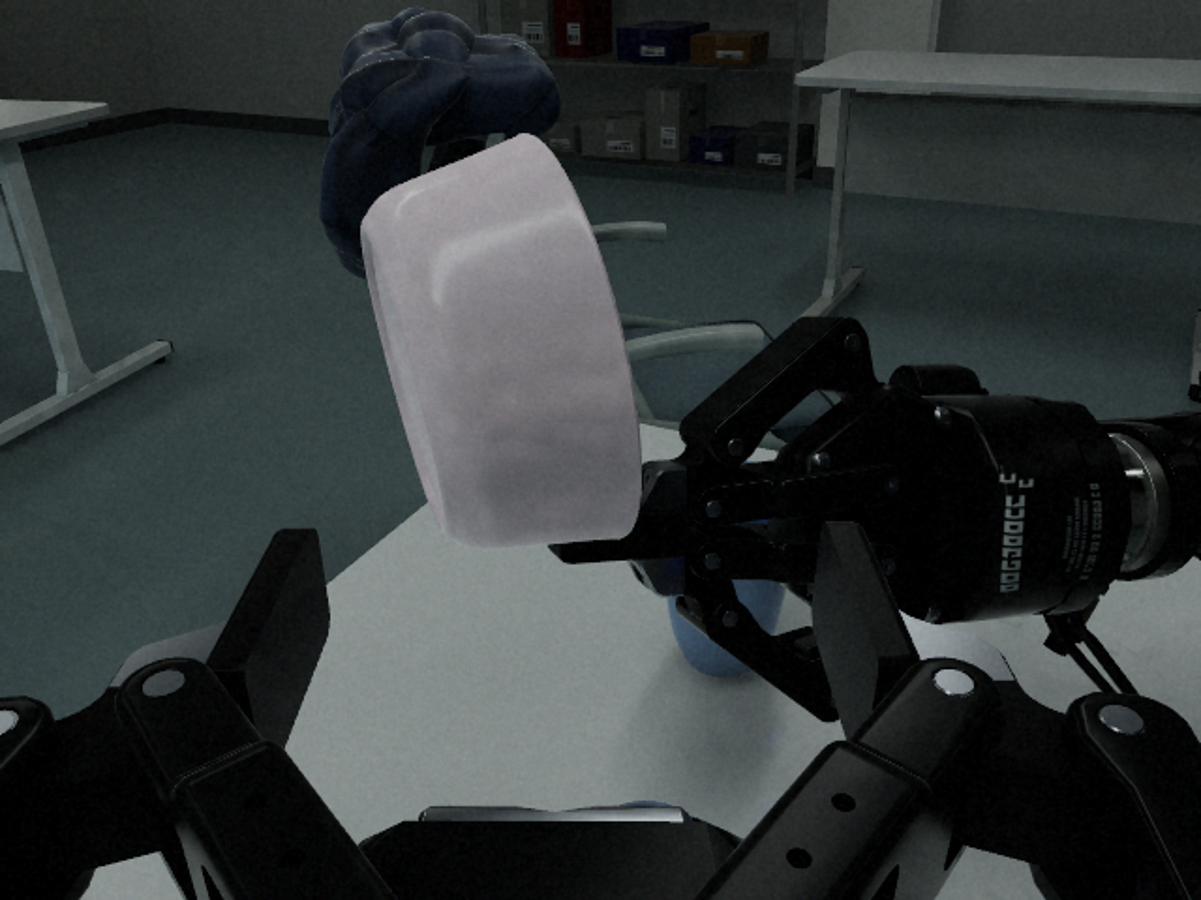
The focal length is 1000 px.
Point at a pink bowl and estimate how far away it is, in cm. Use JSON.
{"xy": [511, 347], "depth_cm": 22.7}
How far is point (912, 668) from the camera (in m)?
0.13
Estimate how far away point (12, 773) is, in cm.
11.4
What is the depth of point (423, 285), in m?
0.23
